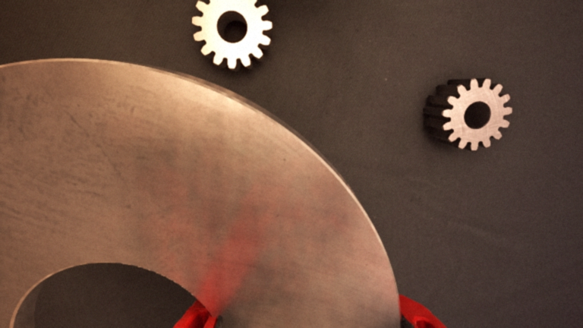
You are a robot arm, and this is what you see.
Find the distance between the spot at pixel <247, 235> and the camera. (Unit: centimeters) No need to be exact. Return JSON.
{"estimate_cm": 7}
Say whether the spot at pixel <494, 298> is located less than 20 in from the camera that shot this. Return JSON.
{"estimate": true}
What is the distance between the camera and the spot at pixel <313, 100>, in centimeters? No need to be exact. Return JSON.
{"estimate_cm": 21}
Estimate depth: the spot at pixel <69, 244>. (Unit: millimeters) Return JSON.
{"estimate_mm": 72}
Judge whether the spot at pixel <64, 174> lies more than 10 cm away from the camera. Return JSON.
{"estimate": false}
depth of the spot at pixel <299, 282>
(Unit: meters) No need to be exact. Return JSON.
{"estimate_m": 0.08}
